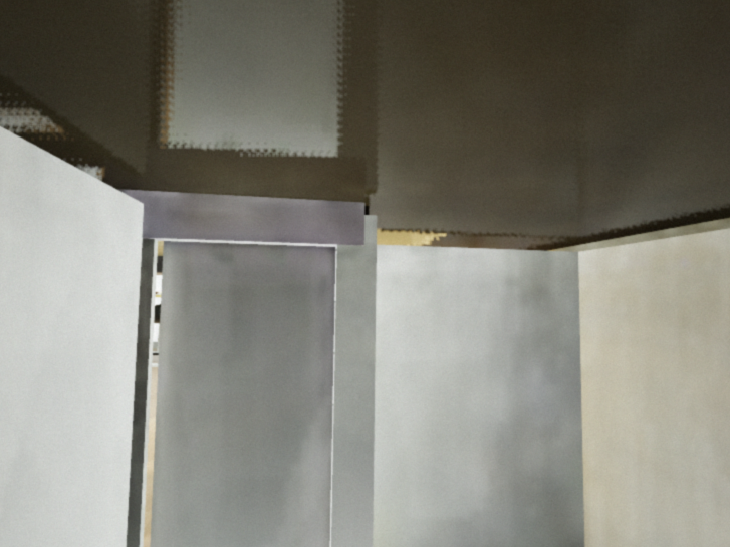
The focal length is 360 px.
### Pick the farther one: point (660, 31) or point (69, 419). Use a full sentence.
Of point (660, 31) and point (69, 419), the one sitting further away is point (69, 419).

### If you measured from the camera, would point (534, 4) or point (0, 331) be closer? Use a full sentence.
Weighing point (534, 4) against point (0, 331) for camera distance, the nearer is point (534, 4).

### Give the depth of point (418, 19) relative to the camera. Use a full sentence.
Measured from the camera, point (418, 19) is 180 mm away.

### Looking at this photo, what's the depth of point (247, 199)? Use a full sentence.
Point (247, 199) appears at a camera distance of 513 mm.

